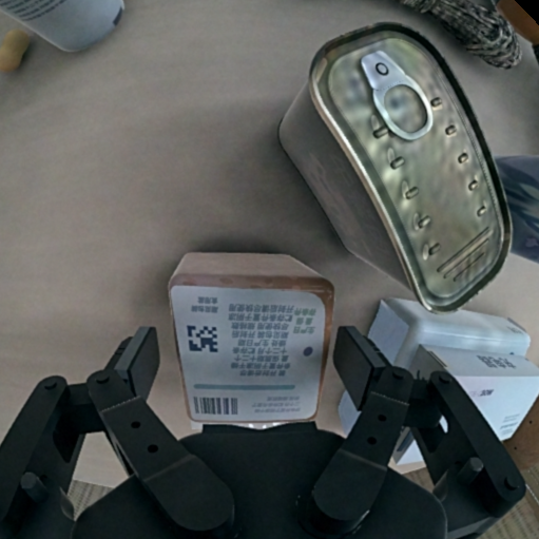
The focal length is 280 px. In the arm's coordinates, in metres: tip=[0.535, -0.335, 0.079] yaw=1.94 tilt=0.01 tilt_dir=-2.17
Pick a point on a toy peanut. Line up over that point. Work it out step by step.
Toy peanut: pixel (7, 68)
Where the gripper would land: (245, 308)
Error right in the picture ≈ -0.154 m
Error up in the picture ≈ 0.173 m
Picture right, in the arm's axes = (cos(yaw), sin(yaw)) = (cos(1.94), sin(1.94)) = (-0.361, 0.933)
Picture up, in the arm's axes = (-sin(yaw), cos(yaw)) = (-0.933, -0.361)
Move = error right × picture right + error up × picture up = -0.154 × (-0.361, 0.933) + 0.173 × (-0.933, -0.361) = (-0.106, -0.206) m
Goal = tip + move = (0.535, -0.335) + (-0.106, -0.206) = (0.429, -0.541) m
Distance to move = √((-0.106)² + (-0.206)²) = 0.232 m
Lined up before moving (within 0.02 m)? 0.232 ≥ 0.02, so no
